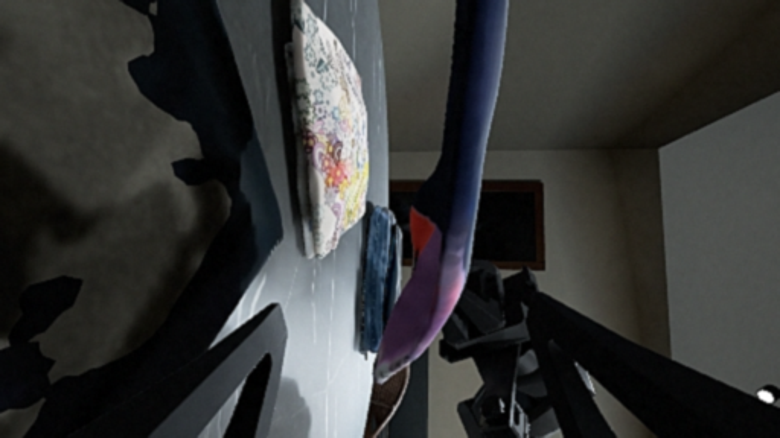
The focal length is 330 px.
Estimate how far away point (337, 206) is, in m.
0.42
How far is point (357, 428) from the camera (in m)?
0.73
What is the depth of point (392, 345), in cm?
18.7
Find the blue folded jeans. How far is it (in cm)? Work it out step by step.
Position in the image: (370, 307)
Endpoints: (366, 352), (383, 207)
Apparent size = √((383 − 366)² + (352 − 207)²) = 146 px
Actual size ≈ 32.0 cm
Distance from the camera = focal length × actual size / apparent size = 330 × 32.0 / 146 = 72.3 cm
